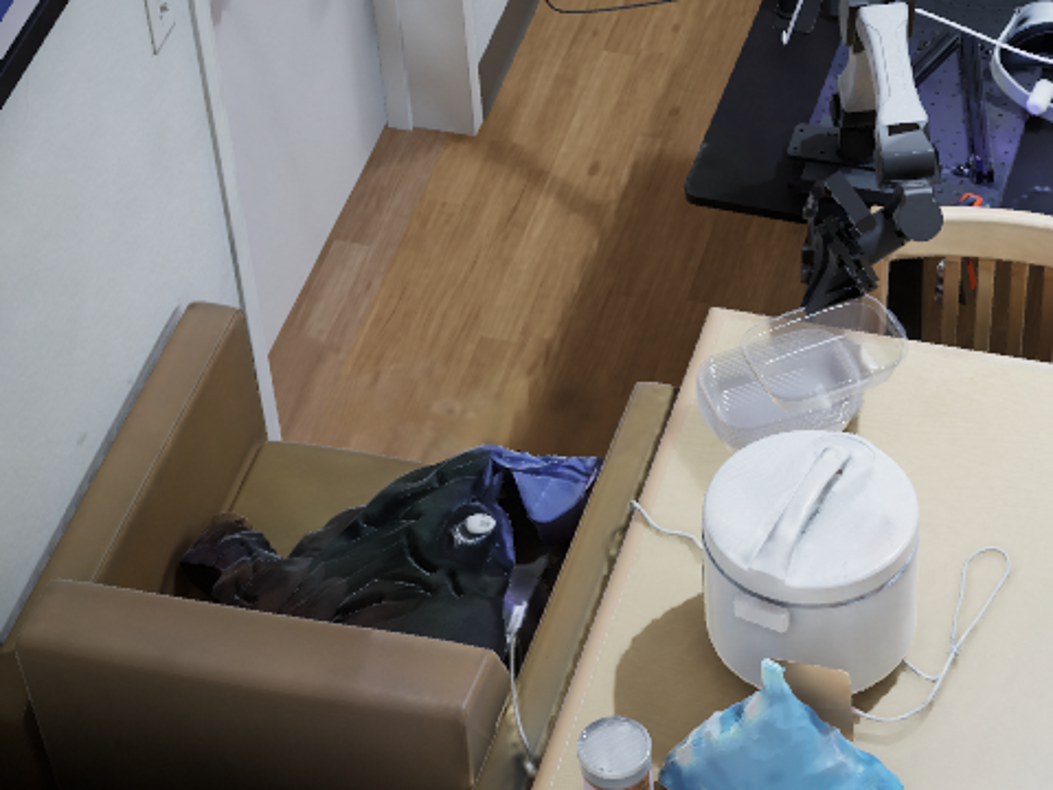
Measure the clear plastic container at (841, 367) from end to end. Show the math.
Physical span ≈ 21.0 cm
Edge pixels: (750, 377), (901, 327)
Span in pixels = √((901 - 750)² + (377 - 327)²) = 159 px
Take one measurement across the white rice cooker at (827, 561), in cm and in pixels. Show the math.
Physical span ≈ 26.2 cm
Edge pixels: (702, 561), (919, 561)
Span in pixels = 919 - 702 = 217 px
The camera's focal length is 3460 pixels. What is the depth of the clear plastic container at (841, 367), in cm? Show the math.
Depth = focal length · physical span / span in pixels = 3460 · 21.0 / 159 = 457.0 cm
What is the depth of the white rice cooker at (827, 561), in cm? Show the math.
Depth = focal length · physical span / span in pixels = 3460 · 26.2 / 217 = 417.8 cm
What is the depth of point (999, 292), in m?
5.85
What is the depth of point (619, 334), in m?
5.81
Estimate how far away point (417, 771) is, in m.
4.28
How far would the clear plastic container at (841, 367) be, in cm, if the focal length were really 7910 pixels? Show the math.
Depth = focal length · physical span / span in pixels = 7910 · 21.0 / 159 = 1044.7 cm
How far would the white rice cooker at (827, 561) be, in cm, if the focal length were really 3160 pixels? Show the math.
Depth = focal length · physical span / span in pixels = 3160 · 26.2 / 217 = 381.5 cm
